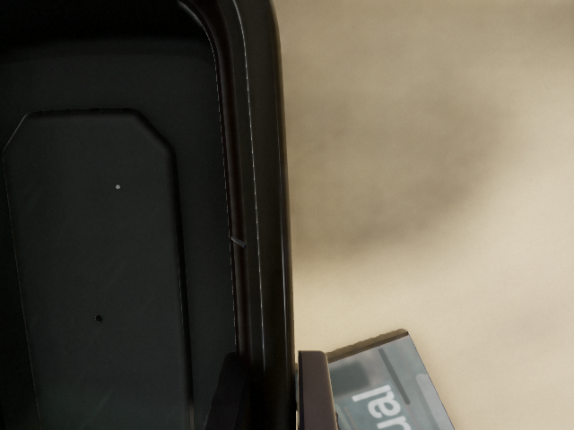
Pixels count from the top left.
### whats closer to the camera the surface at [307, 374] or the surface at [151, 331]
surface at [307, 374]

### whats closer to the camera the surface at [386, 87] or the surface at [236, 174]
surface at [236, 174]

### whats closer to the camera the surface at [25, 258] or the surface at [211, 82]
surface at [211, 82]

